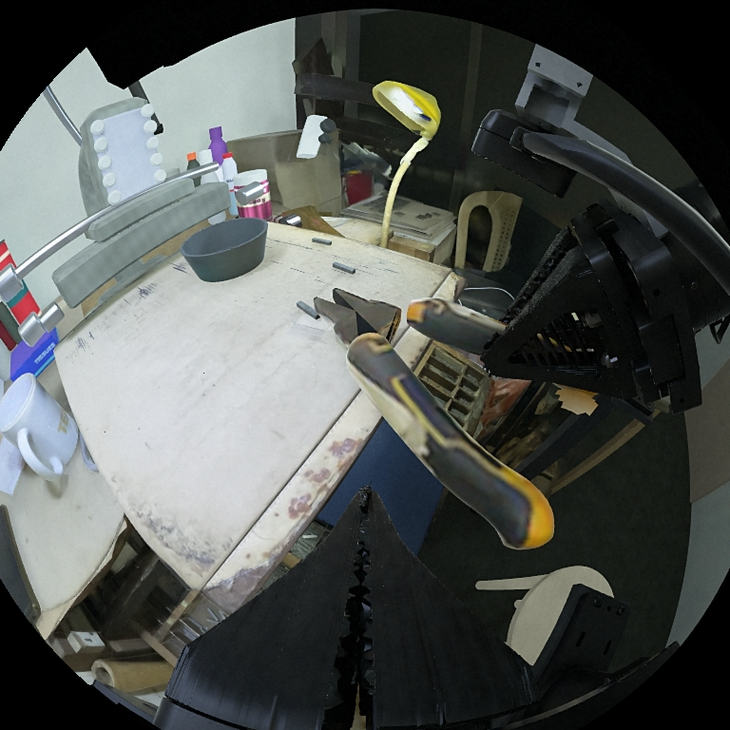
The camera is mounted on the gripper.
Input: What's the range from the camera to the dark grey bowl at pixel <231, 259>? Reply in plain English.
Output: It's roughly 0.223 m from the lens.
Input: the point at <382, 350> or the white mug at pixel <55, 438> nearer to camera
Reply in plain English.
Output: It's the point at <382, 350>.
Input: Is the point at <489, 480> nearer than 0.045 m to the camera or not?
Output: no
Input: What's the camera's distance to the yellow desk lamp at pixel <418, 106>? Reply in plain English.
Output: Roughly 0.268 m.
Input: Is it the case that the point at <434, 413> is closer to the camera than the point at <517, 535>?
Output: no
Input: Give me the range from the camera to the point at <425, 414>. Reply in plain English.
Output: About 0.104 m.
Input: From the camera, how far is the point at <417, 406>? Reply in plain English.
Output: Somewhere near 0.106 m.
